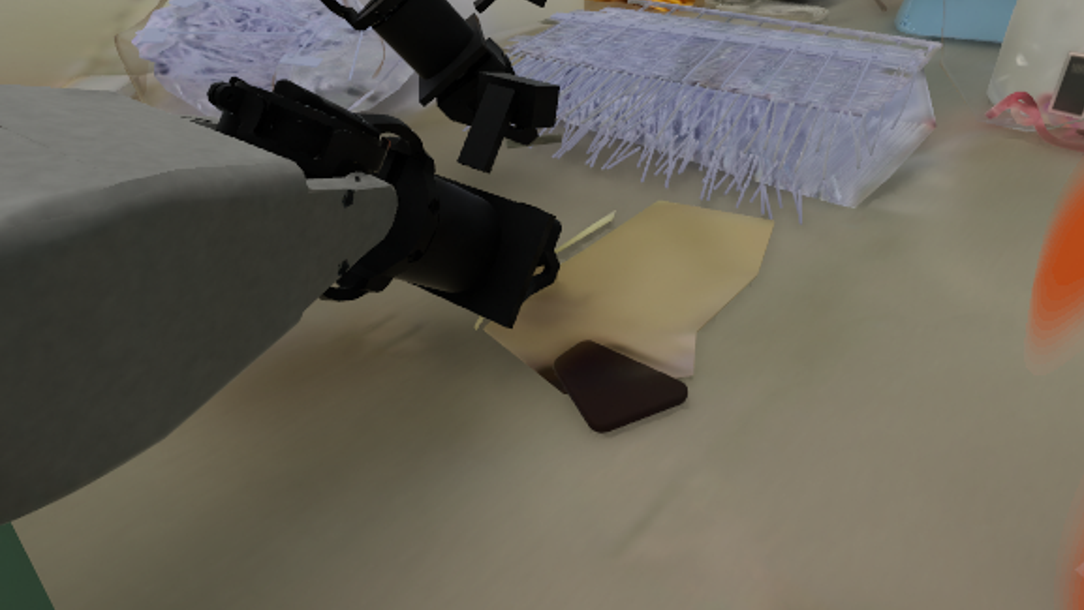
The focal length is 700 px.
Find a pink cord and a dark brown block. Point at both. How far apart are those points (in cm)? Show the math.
Pink cord: at (1013, 100), depth ≈ 72.6 cm
Dark brown block: at (607, 389), depth ≈ 38.8 cm
Offset in the image plane ≈ 48.1 cm
Depth offset = 72.6 - 38.8 = 33.8 cm
Total distance = √(offset in the image plane² + depth offset²) = √(48.1² + 33.8²) = 58.8 cm
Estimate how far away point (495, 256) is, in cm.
38.2
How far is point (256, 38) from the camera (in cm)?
77.5
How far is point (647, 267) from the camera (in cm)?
50.8
